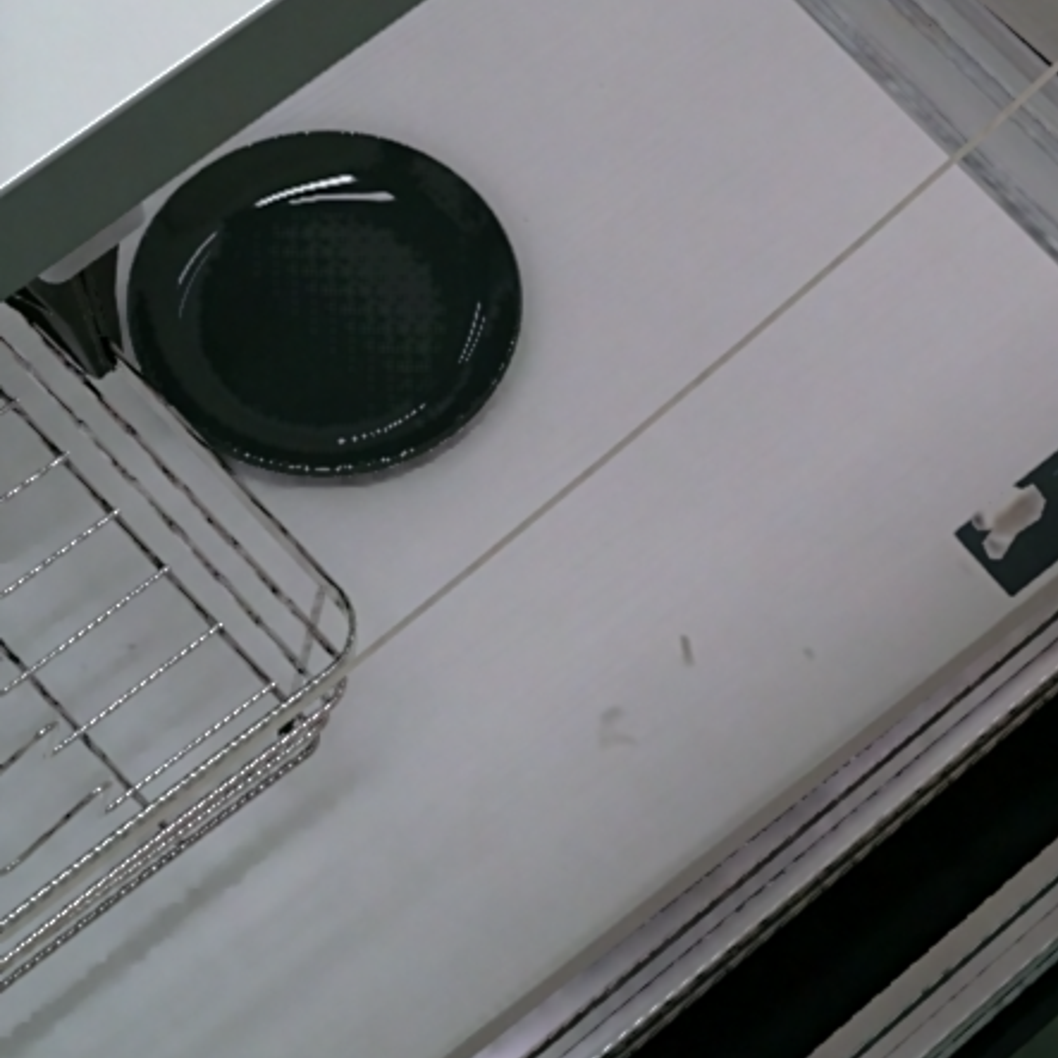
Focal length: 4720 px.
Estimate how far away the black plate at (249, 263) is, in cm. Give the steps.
True size ≈ 15.3 cm
Edge pixels: (127, 303), (523, 303)
Size in pixels = 523 - 127 = 396 px
Depth = focal length × true size / size in pixels = 4720 × 15.3 / 396 = 182.4 cm
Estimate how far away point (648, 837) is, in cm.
176.3
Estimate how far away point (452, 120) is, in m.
1.91
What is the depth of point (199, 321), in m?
1.85
